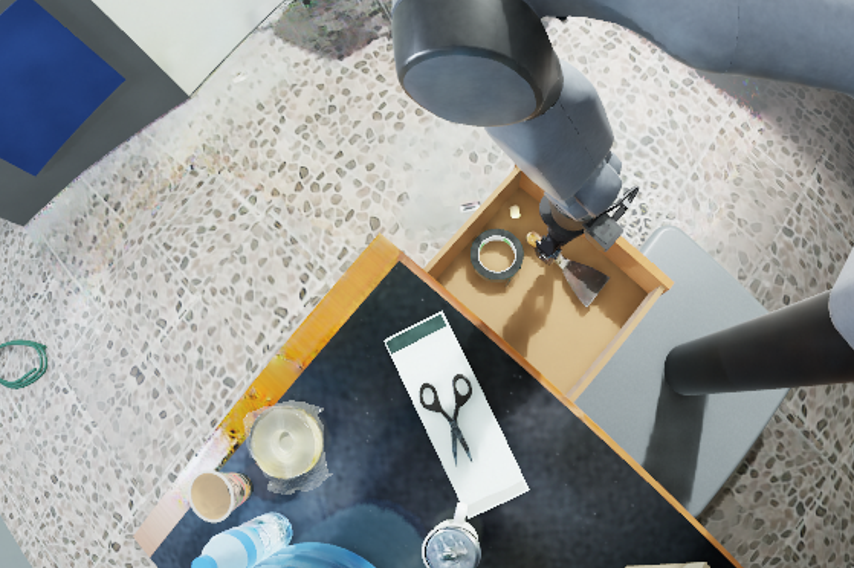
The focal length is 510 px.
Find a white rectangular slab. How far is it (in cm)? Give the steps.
Pixel: (491, 467)
Edge pixels: (413, 325), (499, 505)
Size in pixels = sqrt((499 - 413)**2 + (505 - 325)**2) = 199 px
Real size ~ 29.7 cm
Distance = focal length * real size / size in pixels = 510 * 29.7 / 199 = 76.1 cm
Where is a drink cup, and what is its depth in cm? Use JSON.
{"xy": [210, 486], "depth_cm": 70.0}
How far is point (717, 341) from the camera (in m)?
0.846
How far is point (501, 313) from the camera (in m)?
0.912
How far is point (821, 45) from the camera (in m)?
0.179
